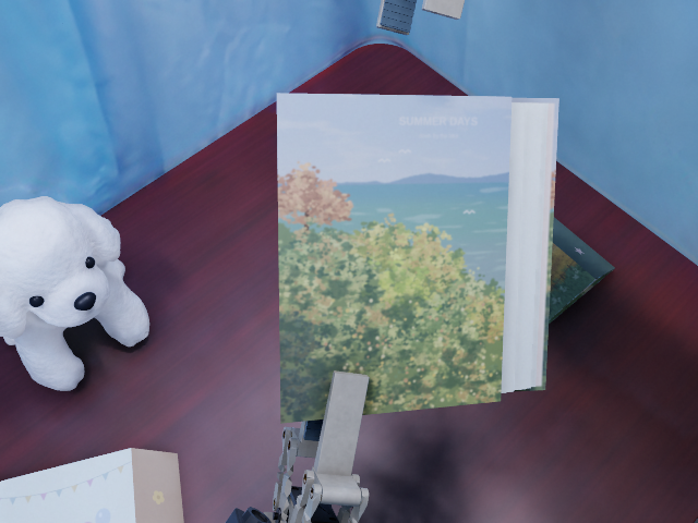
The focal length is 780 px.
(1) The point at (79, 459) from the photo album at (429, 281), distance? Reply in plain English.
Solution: Estimated: 16.6 inches.
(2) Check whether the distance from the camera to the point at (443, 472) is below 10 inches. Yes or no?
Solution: No.
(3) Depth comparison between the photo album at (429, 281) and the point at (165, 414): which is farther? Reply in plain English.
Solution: The point at (165, 414) is deeper.
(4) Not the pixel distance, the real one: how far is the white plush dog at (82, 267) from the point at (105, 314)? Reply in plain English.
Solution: About 4.1 inches apart.
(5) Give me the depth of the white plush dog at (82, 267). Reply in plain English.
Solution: I'd estimate 25.0 inches.
